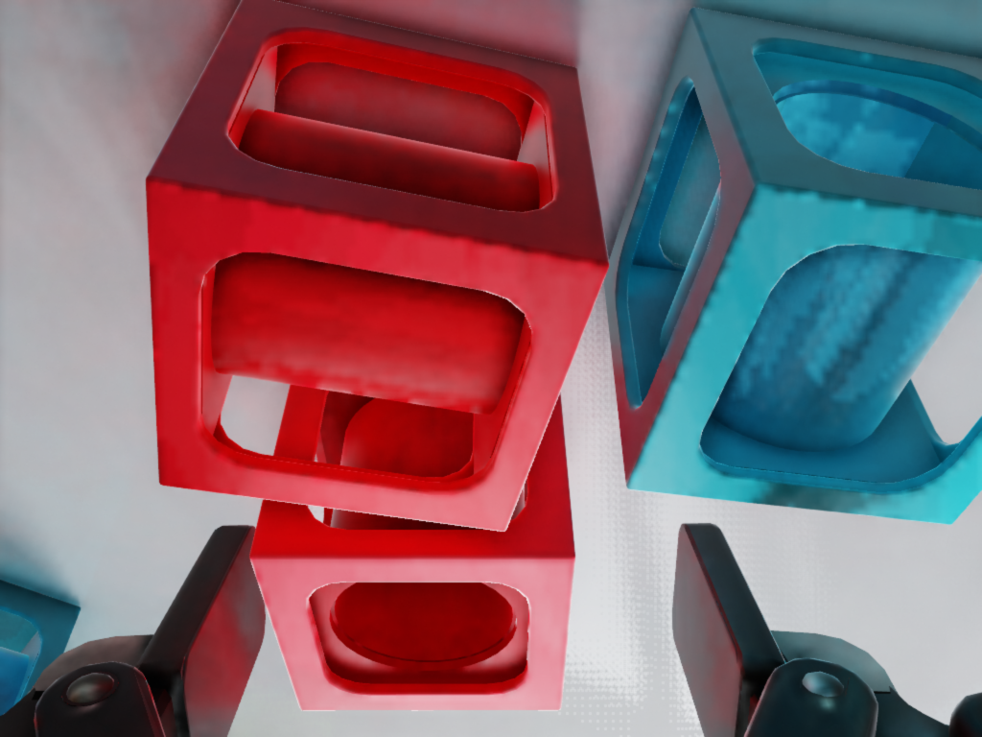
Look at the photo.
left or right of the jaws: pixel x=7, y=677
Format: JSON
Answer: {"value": "left"}
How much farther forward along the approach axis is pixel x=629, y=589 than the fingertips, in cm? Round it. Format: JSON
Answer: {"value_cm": 4}
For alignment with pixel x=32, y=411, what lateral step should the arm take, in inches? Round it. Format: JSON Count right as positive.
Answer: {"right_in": -3}
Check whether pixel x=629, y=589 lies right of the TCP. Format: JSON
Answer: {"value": true}
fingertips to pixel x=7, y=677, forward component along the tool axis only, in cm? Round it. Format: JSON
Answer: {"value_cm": 3}
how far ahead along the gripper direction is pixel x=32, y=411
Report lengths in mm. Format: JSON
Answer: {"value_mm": 20}
